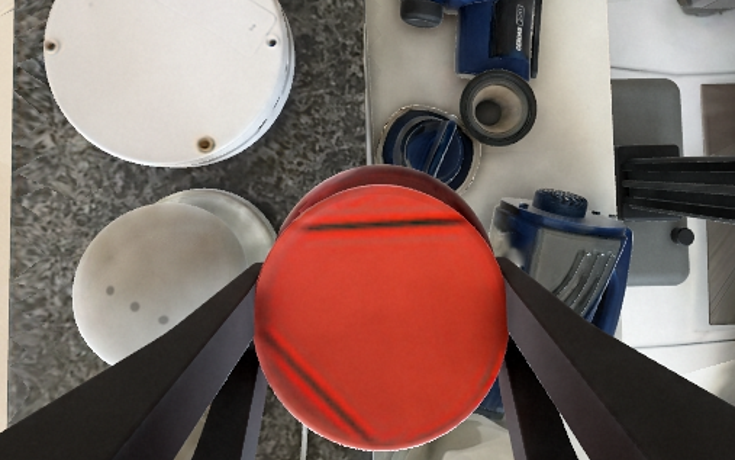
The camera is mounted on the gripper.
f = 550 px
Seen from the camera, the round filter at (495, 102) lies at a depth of 52.7 cm.
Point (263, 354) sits 10.3 cm from the camera.
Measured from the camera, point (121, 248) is 30.3 cm away.
